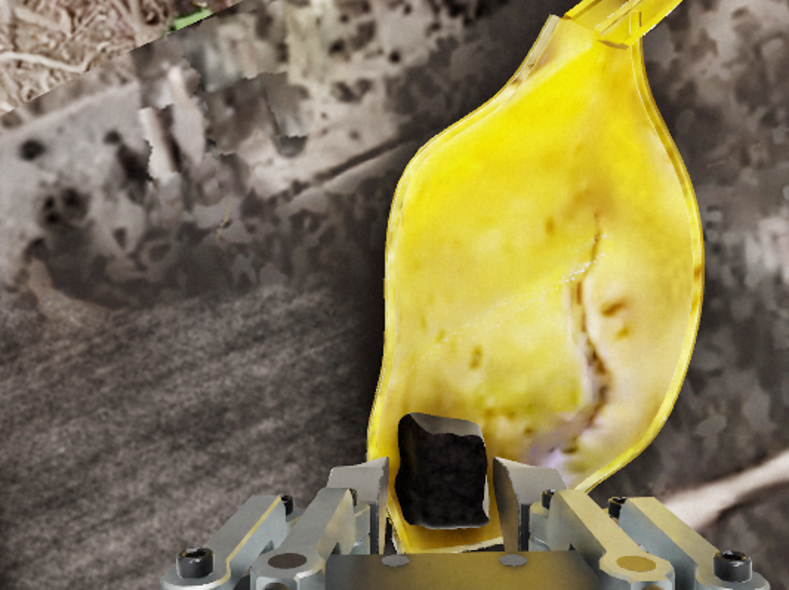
1. Is the gap between the fingertips and the spot at 407,408 smaller than 50 millimetres? Answer yes or no.
Yes
2. Is the gap between the fingertips and the spot at 142,385 smaller than 40 millimetres? Answer yes or no.
No
